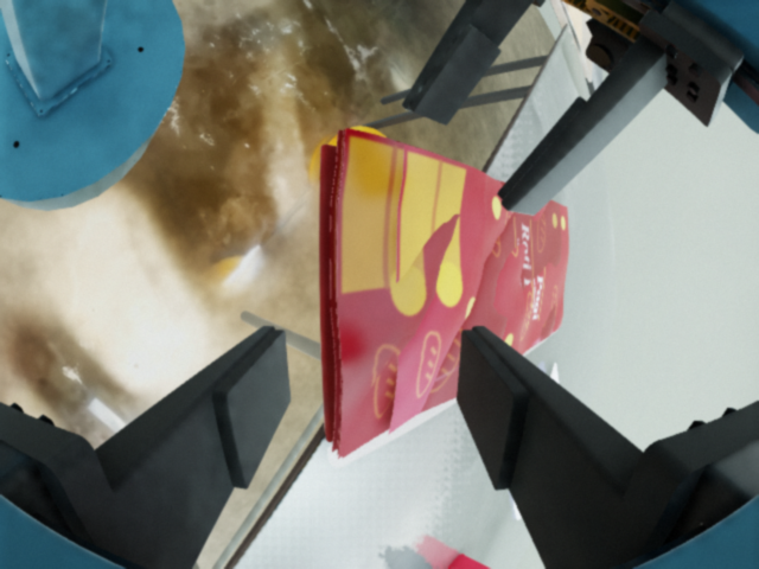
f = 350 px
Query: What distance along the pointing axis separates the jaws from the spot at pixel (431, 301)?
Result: 4 cm.
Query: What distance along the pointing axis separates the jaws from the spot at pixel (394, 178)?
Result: 2 cm.
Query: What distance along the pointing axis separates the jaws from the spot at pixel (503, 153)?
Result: 11 cm.
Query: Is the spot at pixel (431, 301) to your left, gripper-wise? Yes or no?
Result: No.
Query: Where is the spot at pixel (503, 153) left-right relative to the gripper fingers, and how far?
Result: Right: 8 cm.
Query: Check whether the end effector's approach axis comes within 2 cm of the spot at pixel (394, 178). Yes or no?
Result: No.
